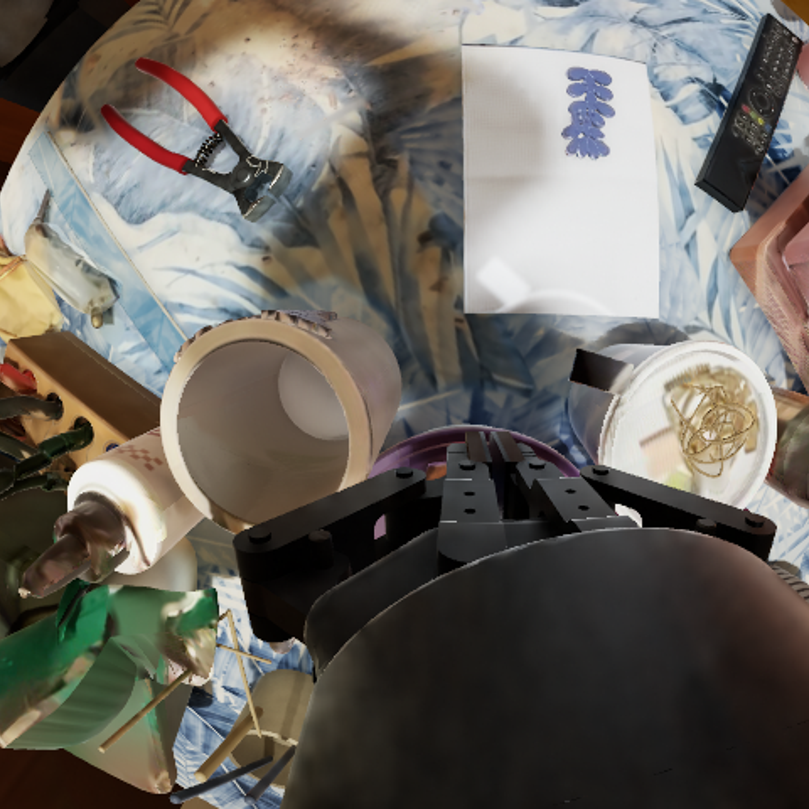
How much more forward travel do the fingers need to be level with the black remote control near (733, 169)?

15.4 centimetres

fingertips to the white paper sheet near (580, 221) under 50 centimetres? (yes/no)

Yes

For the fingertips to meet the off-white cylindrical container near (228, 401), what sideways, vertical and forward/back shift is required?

Left by 13.4 centimetres, up by 0.6 centimetres, forward by 7.6 centimetres

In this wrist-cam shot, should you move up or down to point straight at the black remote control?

Up

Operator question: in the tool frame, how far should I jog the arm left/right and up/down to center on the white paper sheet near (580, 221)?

Right by 8.4 centimetres, up by 11.7 centimetres

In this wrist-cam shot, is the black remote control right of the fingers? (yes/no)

Yes

